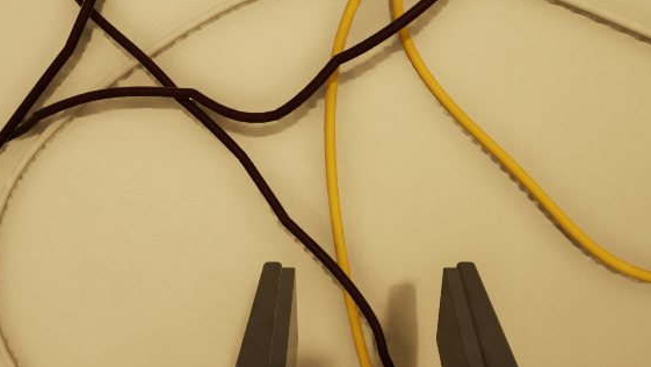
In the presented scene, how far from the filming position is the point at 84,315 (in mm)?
208

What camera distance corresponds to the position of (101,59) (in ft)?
0.663

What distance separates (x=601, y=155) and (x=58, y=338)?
7.24 inches

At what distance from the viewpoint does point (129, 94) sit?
0.189 m

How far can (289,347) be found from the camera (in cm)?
12.4

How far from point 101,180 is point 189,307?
5.1 centimetres

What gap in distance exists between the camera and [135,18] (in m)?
0.200

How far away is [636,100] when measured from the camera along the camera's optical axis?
18.0cm

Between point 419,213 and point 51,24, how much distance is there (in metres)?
0.135

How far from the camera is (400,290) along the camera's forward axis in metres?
0.193

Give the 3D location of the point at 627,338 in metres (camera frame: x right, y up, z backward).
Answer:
(0.091, -0.046, -0.185)

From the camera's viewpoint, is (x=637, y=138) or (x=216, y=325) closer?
(x=637, y=138)

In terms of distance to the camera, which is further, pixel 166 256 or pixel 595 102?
pixel 166 256

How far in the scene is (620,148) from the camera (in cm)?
18.2

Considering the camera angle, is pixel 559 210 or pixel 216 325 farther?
pixel 216 325

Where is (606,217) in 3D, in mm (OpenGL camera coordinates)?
(84, -10, -183)

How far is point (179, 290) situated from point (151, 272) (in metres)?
0.011
